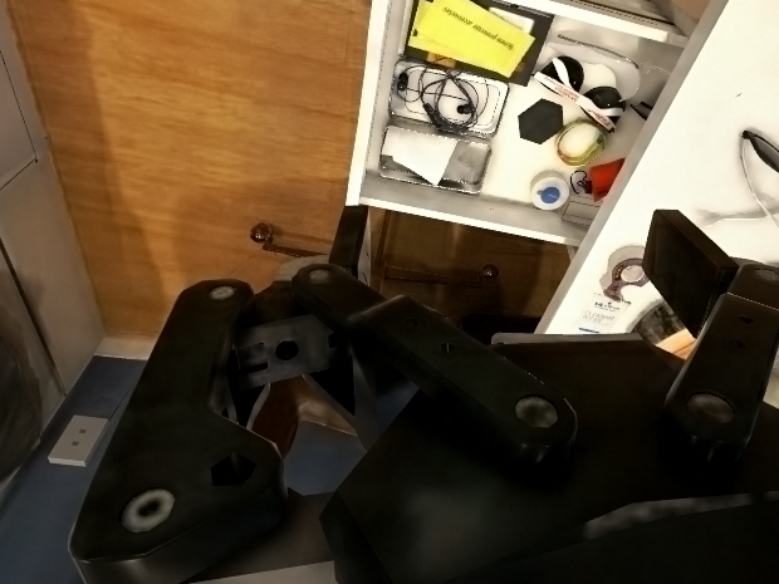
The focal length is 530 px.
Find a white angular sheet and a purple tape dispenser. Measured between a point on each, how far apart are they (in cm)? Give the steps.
White angular sheet: at (419, 151), depth ≈ 73.9 cm
Purple tape dispenser: at (636, 274), depth ≈ 68.9 cm
Offset across the image ≈ 33.3 cm
Depth offset = 73.9 - 68.9 = 5.0 cm
Distance = √(offset across the image² + depth offset²) = √(33.3² + 5.0²) = 33.7 cm
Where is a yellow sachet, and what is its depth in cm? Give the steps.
Pixel: (446, 20)
Edges: (429, 7), (520, 60)
Span in pixels = √((520 - 429)² + (60 - 7)²) = 105 px
Physical span ≈ 12.8 cm
Depth = focal length · physical span / span in pixels = 530 · 12.8 / 105 = 64.6 cm
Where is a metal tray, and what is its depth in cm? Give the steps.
Pixel: (490, 112)
Edges: (390, 87), (503, 111)
Span in pixels = √((503 - 390)² + (111 - 87)²) = 116 px
Physical span ≈ 15.4 cm
Depth = focal length · physical span / span in pixels = 530 · 15.4 / 116 = 70.4 cm
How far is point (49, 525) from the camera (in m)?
1.426
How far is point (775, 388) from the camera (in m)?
0.682
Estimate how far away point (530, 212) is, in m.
0.807
